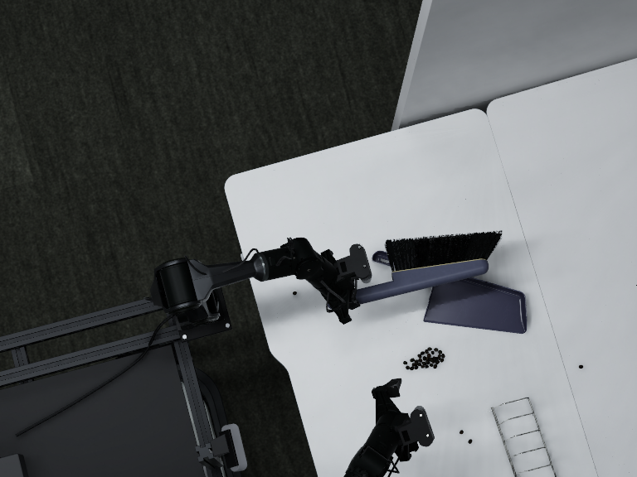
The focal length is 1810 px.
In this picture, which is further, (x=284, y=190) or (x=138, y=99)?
(x=138, y=99)

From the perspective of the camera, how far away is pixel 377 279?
3.914 meters

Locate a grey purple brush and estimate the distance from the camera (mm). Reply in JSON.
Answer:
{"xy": [435, 258], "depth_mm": 3741}

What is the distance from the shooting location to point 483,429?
3.866 meters

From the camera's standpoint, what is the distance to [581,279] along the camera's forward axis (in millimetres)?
3920

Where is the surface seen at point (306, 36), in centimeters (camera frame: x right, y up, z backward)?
(-3.2, 53.3, -476.5)

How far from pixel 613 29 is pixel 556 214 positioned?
0.470 m

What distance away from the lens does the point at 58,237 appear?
4.673 meters

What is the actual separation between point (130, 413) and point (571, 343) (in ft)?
3.134

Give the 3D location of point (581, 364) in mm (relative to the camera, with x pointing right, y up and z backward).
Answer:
(566, -272, -3891)

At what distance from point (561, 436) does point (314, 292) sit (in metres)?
0.611

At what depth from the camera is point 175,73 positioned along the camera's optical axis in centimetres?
474.5

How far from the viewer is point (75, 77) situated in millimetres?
4740

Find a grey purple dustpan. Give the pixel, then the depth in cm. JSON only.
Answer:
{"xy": [467, 301], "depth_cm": 390.6}

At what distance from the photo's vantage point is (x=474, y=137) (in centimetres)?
396.6

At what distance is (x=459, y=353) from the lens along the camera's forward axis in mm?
3891

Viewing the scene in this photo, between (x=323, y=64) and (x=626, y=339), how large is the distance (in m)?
1.268

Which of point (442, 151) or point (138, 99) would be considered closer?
point (442, 151)
